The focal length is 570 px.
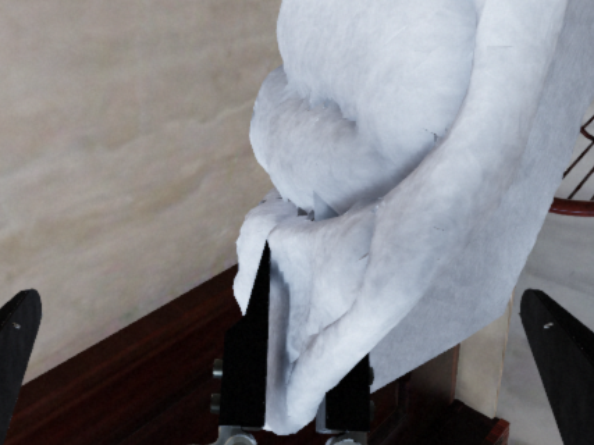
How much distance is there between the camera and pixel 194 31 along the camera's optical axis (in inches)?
15.68

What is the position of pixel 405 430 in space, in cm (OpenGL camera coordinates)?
(22.4, -43.0, -118.3)

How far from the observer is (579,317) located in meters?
1.06

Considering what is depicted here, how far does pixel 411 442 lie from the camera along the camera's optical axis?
1.23m

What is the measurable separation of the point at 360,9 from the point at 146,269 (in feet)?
1.09

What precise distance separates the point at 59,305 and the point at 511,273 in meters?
0.31

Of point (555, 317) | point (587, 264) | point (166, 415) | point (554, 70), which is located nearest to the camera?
point (555, 317)

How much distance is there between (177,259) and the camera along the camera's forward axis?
0.45 meters

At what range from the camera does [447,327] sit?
0.37m

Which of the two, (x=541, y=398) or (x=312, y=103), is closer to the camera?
(x=312, y=103)

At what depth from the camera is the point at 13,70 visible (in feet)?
1.04

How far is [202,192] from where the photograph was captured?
0.45 meters

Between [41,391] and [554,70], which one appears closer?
[554,70]

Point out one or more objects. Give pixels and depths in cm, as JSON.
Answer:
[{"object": "reddish-brown basket", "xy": [569, 206], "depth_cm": 57.0}]

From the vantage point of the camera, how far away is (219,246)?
479mm

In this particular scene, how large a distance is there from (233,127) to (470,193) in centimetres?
36.0

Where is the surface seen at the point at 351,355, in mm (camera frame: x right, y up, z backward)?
(13, -33, -141)

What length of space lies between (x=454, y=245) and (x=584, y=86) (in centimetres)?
25.5
